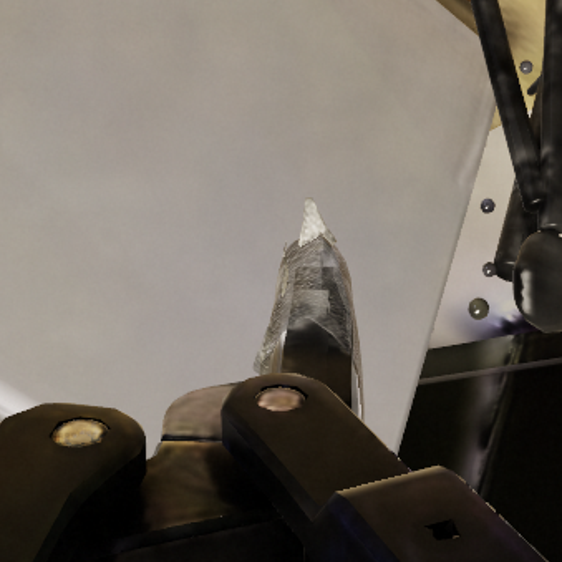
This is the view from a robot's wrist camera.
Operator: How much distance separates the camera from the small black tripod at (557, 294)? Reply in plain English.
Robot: Around 386 millimetres.
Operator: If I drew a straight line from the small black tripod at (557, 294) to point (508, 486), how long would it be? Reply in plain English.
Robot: ~683 millimetres
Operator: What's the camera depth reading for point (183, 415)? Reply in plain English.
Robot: The camera is 130 millimetres from point (183, 415).
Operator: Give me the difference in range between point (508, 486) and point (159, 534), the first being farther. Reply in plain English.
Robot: About 929 millimetres further away.
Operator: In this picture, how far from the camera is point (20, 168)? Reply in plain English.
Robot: Depth: 404 millimetres.
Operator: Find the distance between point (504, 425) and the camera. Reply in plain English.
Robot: Roughly 1085 millimetres from the viewpoint.
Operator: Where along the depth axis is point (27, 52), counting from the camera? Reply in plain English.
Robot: Its depth is about 419 millimetres.
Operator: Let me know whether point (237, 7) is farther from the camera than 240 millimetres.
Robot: yes
